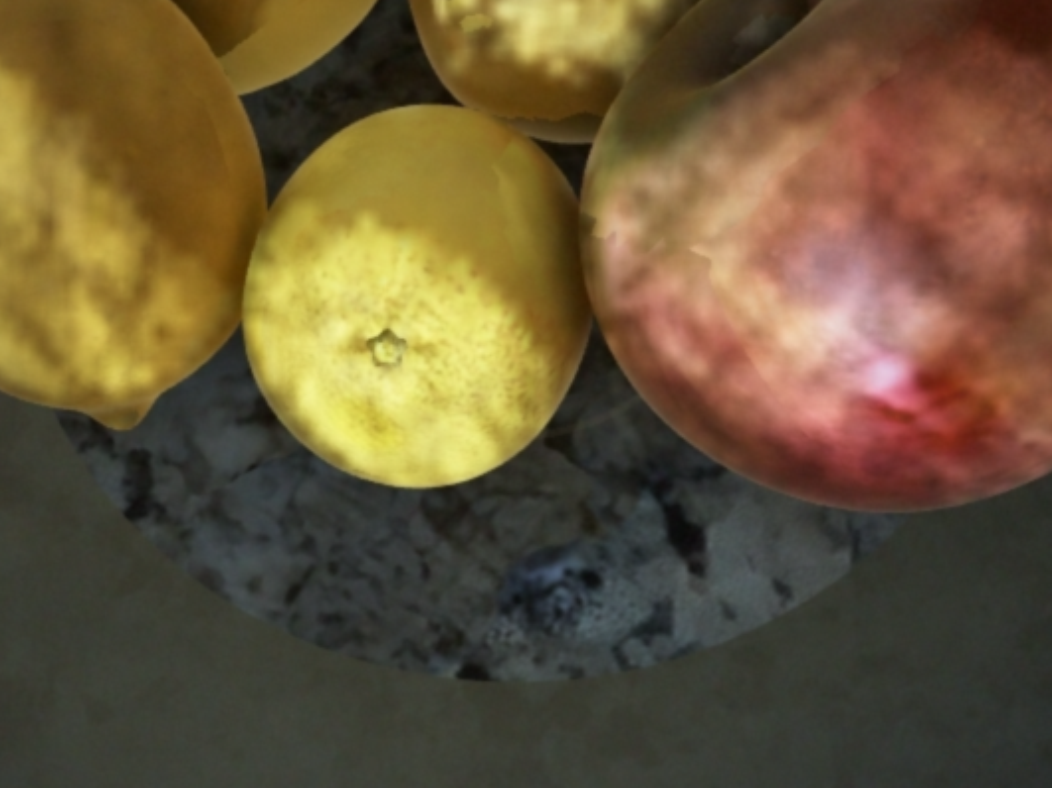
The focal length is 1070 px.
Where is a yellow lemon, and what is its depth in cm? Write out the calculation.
Pixel: (422, 325)
Edges: (359, 477), (481, 113)
Span in pixels = sqrt((481 - 359)**2 + (477 - 113)**2) = 384 px
Real span ~ 5.4 cm
Depth = focal length * real span / span in pixels = 1070 * 5.4 / 384 = 15.0 cm
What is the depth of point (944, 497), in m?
0.131
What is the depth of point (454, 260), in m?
0.138
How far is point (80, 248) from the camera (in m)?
0.135
